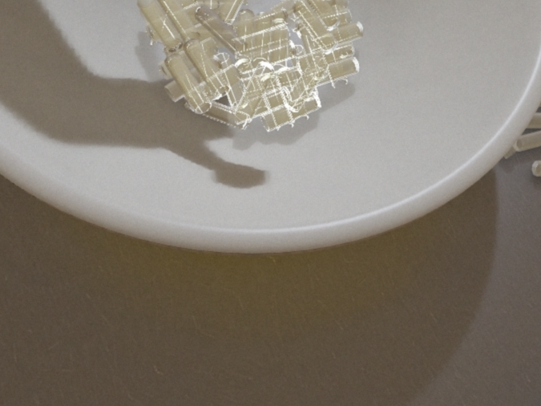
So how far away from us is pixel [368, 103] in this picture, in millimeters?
382 millimetres
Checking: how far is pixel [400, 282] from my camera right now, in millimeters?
358 millimetres
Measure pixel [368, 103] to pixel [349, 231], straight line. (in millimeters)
173 millimetres
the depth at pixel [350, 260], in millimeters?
363 millimetres
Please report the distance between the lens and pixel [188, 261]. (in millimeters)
358 millimetres
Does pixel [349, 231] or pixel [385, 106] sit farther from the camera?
pixel [385, 106]
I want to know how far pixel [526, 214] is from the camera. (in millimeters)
382 millimetres
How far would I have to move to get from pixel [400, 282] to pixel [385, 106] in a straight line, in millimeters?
144 millimetres
